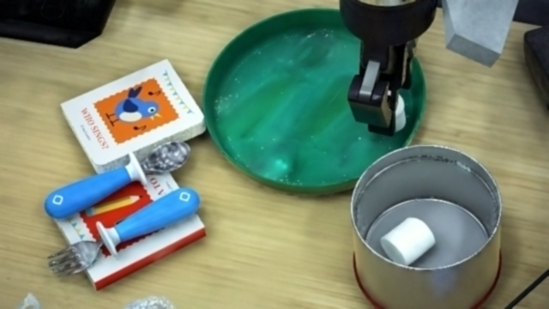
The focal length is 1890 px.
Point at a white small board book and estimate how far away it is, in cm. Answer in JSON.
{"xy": [99, 124], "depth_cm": 156.4}
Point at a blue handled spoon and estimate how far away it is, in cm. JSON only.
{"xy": [159, 161], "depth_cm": 153.7}
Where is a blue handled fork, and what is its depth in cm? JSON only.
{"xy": [141, 220], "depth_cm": 149.2}
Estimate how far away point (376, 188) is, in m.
1.458
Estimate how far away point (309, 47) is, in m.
1.615
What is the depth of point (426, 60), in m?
1.601
